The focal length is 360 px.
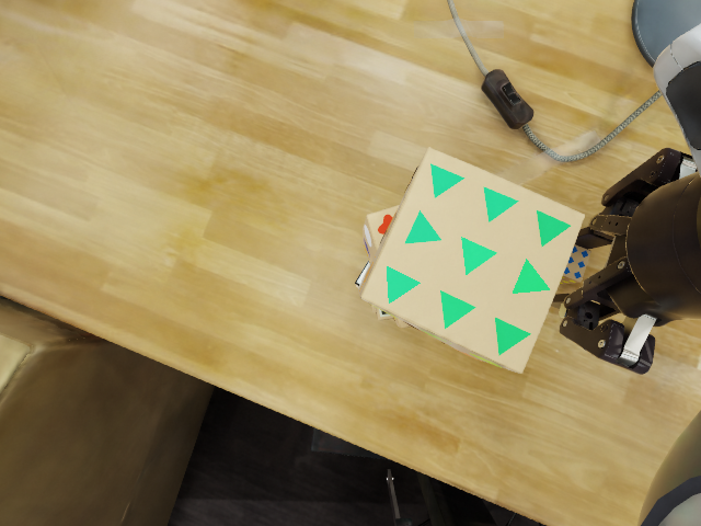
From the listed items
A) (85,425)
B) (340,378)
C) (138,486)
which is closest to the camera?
(340,378)

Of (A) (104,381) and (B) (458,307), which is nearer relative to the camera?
(B) (458,307)

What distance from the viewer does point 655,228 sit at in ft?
0.55

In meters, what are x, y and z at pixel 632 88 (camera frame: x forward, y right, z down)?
(0.349, 0.280, -0.174)

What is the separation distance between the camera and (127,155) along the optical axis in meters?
0.36

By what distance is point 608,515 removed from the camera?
1.012 feet

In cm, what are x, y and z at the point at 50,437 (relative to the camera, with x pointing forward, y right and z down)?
(35.7, -29.0, 16.9)

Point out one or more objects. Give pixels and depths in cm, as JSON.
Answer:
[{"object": "lamp cord", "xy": [613, 135], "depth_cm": 32.8}, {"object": "puzzle cube", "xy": [471, 293], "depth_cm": 11.2}, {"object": "black switch", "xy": [496, 94], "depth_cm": 33.7}]

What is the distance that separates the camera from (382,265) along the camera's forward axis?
0.375 feet

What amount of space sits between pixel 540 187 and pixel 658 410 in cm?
22.7

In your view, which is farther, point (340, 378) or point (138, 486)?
point (138, 486)

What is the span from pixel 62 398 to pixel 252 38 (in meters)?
0.40

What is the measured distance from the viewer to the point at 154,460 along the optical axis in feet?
2.31

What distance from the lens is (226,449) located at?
103.1cm

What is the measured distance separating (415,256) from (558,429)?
30.3cm

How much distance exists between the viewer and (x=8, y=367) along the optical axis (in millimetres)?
284

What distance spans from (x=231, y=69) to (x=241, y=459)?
1017mm

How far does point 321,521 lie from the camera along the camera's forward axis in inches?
39.41
